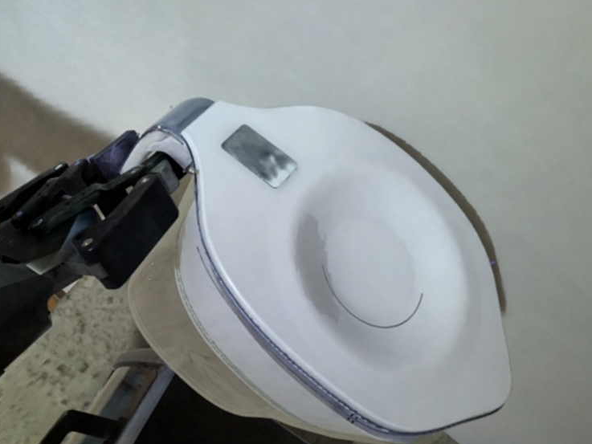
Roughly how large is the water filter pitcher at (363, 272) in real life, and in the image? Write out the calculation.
True size ≈ 21.0 cm
Edges: (214, 102), (486, 412)
Apparent size = √((486 - 214)² + (412 - 102)²) = 412 px
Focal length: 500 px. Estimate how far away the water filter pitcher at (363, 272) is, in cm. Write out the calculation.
Depth = focal length · true size / apparent size = 500 · 21.0 / 412 = 25.5 cm
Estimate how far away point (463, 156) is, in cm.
37.0
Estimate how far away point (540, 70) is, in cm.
30.0
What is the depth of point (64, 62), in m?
0.59
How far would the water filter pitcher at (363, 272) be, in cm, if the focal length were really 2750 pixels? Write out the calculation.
Depth = focal length · true size / apparent size = 2750 · 21.0 / 412 = 140.2 cm
